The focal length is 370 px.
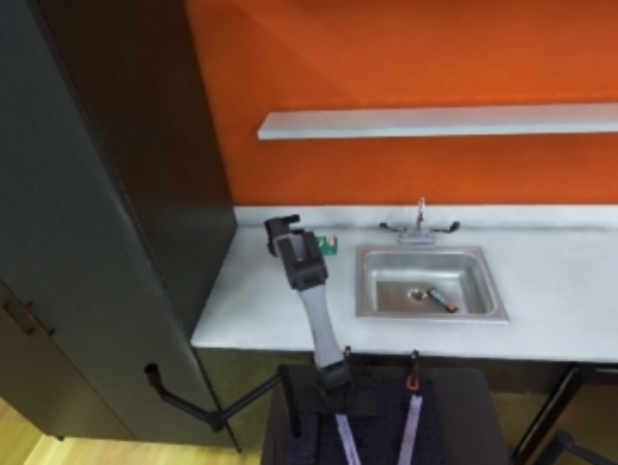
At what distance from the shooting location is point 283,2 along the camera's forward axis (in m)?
1.13

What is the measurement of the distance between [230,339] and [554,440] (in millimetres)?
879

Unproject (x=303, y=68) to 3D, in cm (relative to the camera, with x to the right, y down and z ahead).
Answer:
(-1.3, -53.2, 123.8)

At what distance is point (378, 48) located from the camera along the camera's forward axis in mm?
1177

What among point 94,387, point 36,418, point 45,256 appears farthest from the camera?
point 36,418

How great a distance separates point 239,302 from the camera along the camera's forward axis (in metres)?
1.31

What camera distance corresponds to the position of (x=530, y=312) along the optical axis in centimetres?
117.6

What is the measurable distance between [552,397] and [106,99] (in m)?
1.51

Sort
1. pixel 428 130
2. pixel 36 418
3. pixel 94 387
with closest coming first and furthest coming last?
pixel 428 130 < pixel 94 387 < pixel 36 418

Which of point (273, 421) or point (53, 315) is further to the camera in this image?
point (53, 315)

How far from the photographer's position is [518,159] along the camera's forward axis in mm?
1346

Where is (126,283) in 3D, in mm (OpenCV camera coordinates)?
(-486, 138, 1014)

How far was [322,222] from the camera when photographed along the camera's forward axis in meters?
1.60

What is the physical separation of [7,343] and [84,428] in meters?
0.64

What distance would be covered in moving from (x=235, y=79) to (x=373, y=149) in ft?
1.76

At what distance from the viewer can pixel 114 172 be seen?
827 mm

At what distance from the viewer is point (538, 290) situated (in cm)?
124.5

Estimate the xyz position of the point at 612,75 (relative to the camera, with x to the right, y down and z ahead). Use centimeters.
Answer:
(94.0, -48.3, 115.0)

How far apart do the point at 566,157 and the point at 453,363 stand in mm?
844

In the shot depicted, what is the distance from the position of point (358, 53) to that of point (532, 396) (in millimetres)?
1230

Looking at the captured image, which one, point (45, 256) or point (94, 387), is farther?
point (94, 387)

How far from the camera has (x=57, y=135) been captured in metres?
0.75

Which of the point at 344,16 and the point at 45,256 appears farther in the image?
the point at 344,16
